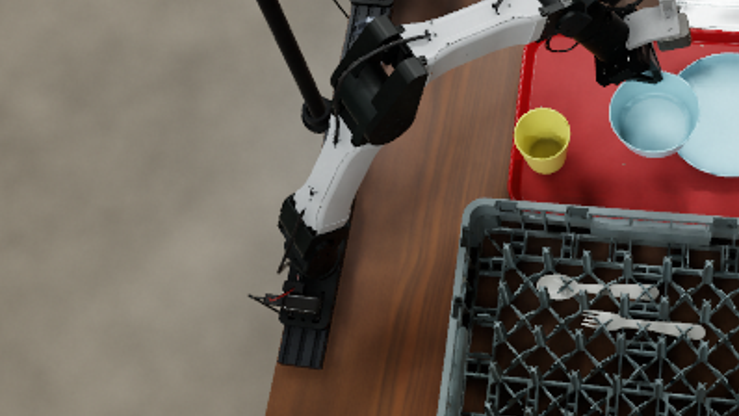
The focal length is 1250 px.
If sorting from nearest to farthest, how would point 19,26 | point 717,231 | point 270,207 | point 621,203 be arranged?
point 717,231 → point 621,203 → point 270,207 → point 19,26

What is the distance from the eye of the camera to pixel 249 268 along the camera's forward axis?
2636 mm

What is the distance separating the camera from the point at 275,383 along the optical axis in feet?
5.714

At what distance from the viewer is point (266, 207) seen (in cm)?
267.4

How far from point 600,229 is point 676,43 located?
0.268 meters

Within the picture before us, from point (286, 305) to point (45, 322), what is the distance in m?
1.121

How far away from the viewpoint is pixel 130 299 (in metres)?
2.668

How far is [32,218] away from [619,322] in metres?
1.558

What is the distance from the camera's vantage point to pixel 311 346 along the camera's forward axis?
5.668ft

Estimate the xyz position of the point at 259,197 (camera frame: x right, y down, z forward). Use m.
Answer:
(-0.234, -0.022, 2.684)

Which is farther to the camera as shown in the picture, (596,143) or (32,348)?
(32,348)

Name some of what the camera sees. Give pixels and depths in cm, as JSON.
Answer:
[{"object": "white plastic fork", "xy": [660, 325], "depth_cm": 163.1}, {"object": "light blue bowl", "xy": [663, 127], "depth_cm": 167.4}, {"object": "yellow cup", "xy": [539, 142], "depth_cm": 176.8}]

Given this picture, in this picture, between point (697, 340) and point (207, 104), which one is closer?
point (697, 340)

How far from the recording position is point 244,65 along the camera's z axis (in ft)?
9.176

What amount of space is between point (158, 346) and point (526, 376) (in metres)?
1.146

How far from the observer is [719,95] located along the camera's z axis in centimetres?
173.6

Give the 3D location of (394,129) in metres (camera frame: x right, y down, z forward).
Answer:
(0.029, -0.091, 1.450)

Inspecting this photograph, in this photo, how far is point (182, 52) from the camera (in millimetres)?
2840
